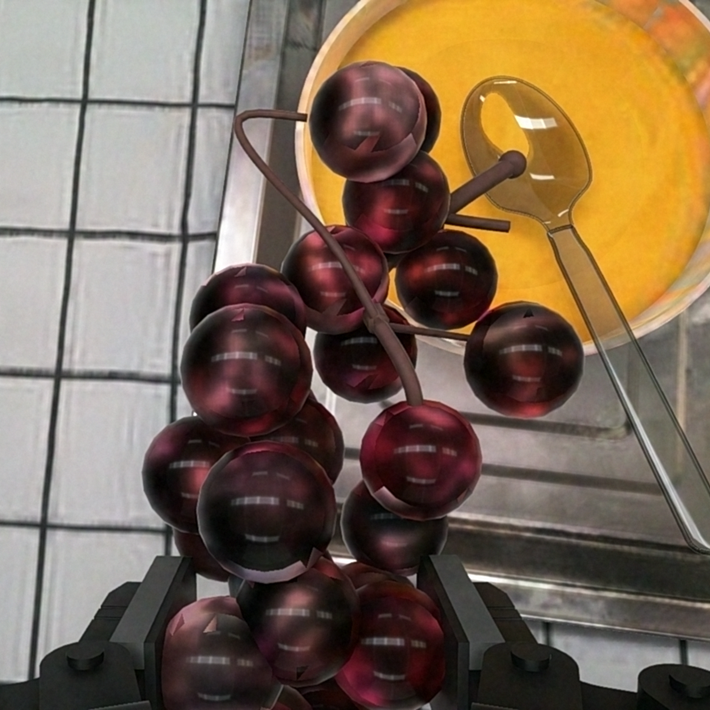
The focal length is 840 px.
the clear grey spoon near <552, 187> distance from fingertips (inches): 5.3
